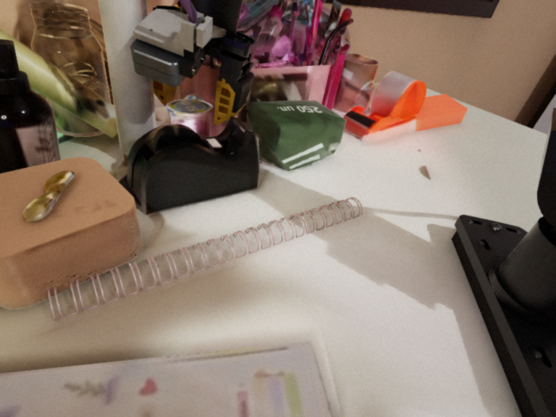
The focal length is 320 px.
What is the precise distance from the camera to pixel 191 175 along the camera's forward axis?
30.9 cm

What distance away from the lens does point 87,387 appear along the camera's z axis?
0.171m

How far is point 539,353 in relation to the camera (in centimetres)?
21.3

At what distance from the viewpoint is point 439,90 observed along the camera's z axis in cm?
106.6

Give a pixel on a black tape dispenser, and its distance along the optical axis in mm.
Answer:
(191, 169), 306 mm

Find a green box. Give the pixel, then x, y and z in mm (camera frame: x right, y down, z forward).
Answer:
(297, 130), at (23, -94, 392)

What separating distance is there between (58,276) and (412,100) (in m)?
0.551

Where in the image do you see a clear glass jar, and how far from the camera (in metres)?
(82, 53), 0.347 metres

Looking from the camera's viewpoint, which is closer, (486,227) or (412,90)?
(486,227)

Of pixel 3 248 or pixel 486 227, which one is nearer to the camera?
pixel 3 248

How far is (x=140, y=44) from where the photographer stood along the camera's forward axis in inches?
10.34

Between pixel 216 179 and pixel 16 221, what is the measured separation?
6.45 inches

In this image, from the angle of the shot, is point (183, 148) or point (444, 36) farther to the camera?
point (444, 36)

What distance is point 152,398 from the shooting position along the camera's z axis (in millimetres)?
171

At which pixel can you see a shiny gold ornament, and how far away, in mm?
[32, 212], 211 mm

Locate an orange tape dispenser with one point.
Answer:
(387, 111)

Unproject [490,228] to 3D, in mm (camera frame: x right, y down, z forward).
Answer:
(213, 20, 324)

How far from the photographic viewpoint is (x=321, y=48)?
1.690 feet

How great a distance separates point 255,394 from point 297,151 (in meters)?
0.287

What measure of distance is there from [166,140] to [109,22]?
4.20 inches

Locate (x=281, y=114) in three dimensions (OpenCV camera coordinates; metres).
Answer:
(0.004, -0.113, 0.388)

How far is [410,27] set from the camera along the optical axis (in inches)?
30.93
